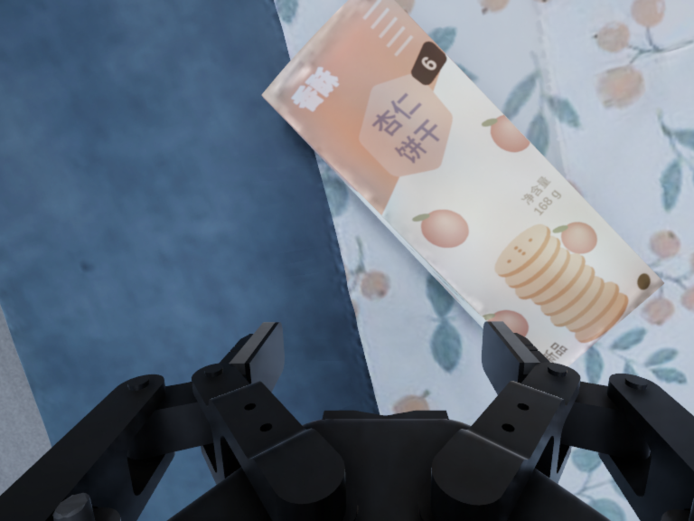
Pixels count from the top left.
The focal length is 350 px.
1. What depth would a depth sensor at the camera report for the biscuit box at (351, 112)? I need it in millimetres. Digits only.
193
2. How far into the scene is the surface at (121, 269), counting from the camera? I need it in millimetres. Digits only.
276
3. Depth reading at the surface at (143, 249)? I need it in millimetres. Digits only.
273
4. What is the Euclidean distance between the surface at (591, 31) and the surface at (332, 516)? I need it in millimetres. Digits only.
306
